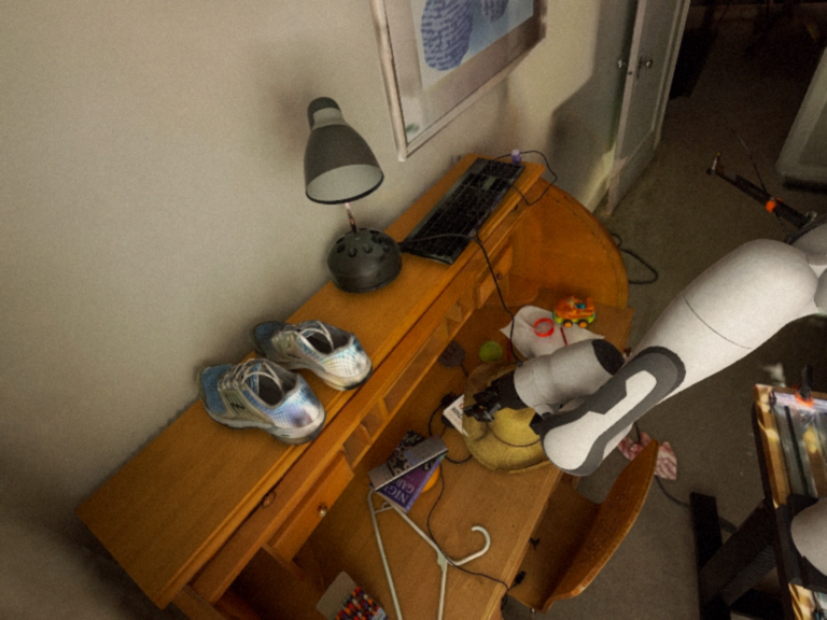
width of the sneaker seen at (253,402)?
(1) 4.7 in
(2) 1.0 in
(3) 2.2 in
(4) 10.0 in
(1)
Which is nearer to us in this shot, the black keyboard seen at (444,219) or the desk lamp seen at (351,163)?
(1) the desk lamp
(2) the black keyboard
(1)
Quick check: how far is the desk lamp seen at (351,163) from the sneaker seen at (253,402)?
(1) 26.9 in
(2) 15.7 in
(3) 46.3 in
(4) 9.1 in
(2)
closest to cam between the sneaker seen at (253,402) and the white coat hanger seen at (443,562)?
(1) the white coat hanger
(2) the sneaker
(2)
